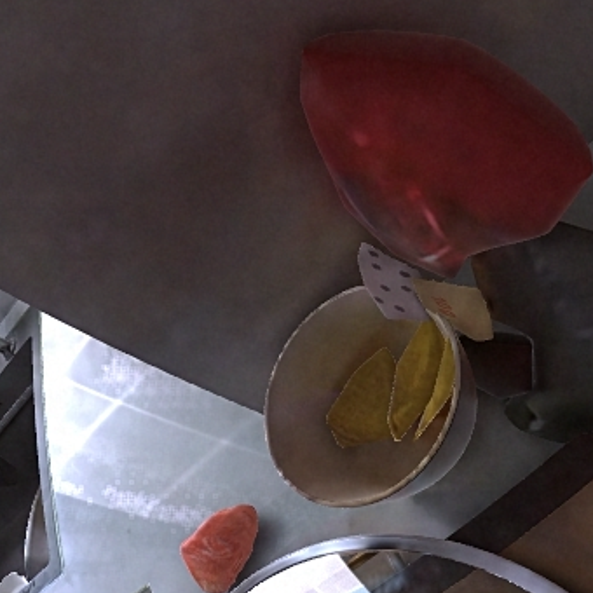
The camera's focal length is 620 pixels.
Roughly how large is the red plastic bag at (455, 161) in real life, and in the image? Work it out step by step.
Physical size ≈ 12.6 cm
Opposite edges: (322, 35), (536, 237)
Size in pixels = √((536 - 322)² + (237 - 35)²) = 294 px
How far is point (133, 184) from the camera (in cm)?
28.7
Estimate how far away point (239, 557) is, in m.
0.388
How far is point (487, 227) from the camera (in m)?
0.250
